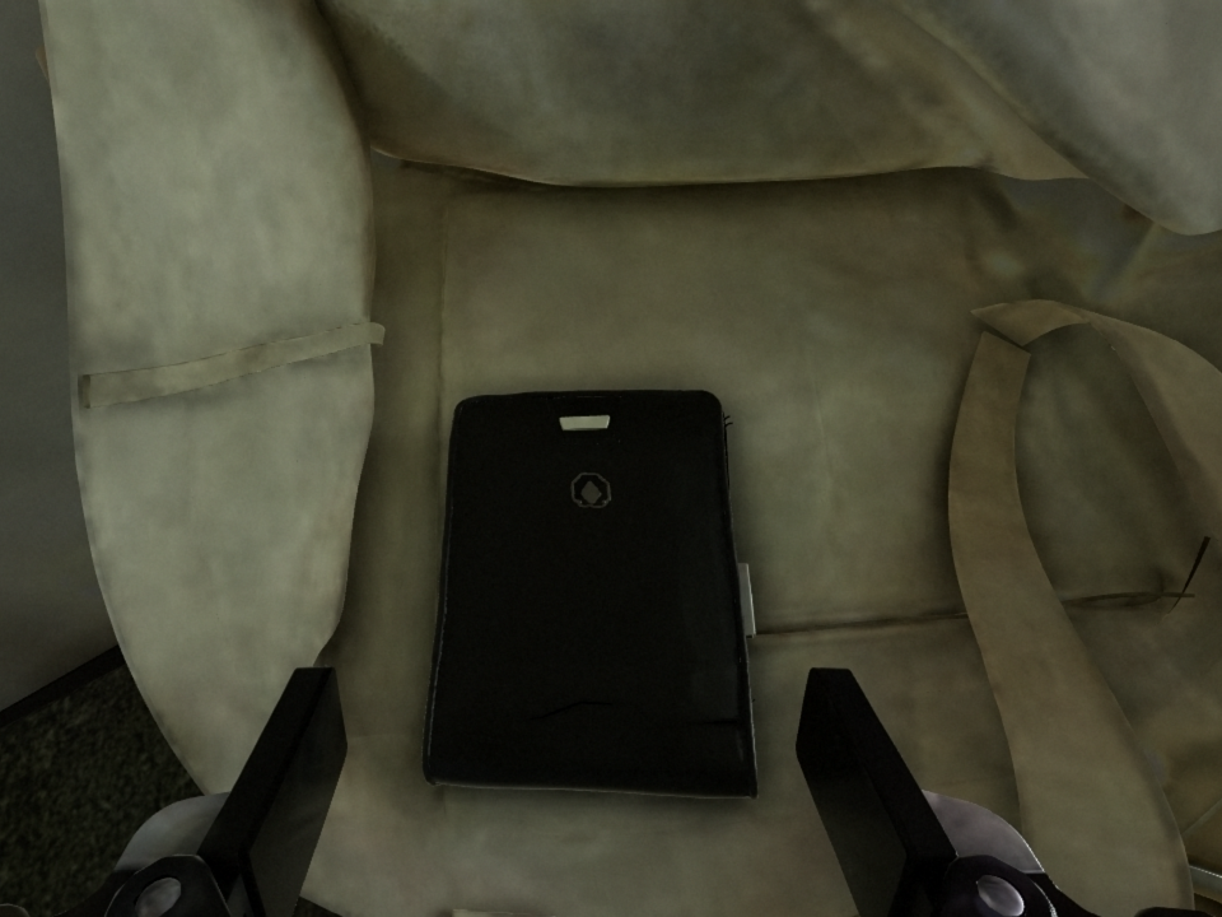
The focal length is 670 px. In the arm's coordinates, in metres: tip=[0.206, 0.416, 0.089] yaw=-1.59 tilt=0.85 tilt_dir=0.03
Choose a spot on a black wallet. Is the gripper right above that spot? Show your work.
Black wallet: pixel (578, 678)
Where the gripper would land: (572, 678)
Offset right in the image ≈ 0.001 m
Offset up in the image ≈ 0.000 m
Image right, in the arm's axes = (cos(yaw), sin(yaw)) = (cos(-1.59), sin(-1.59)) = (-0.019, -1.000)
Image up, in the arm's axes = (-sin(yaw), cos(yaw)) = (1.000, -0.019)
Move = offset right · image right + offset up · image up = 0.001 · (-0.019, -1.000) + 0.000 · (1.000, -0.019) = (0.000, -0.001) m
Target = tip + move = (0.206, 0.416) + (0.000, -0.001) = (0.206, 0.415) m
Length of the move = √(0.000² + (-0.001)²) = 0.001 m
Lined up (within 0.02 m)? 0.001 < 0.02, so yes
